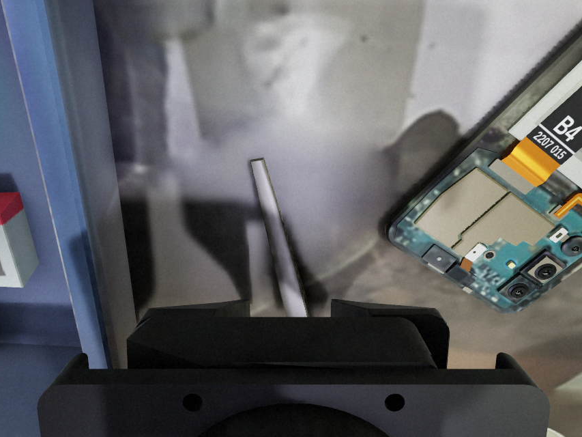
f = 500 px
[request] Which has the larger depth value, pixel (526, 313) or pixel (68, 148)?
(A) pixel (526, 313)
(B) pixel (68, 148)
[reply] A
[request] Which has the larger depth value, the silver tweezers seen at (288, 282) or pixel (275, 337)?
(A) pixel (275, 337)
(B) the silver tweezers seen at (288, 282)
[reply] B
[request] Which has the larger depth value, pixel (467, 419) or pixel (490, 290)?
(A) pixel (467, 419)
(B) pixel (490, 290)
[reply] B
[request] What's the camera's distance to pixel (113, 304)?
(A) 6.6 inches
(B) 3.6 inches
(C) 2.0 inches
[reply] A
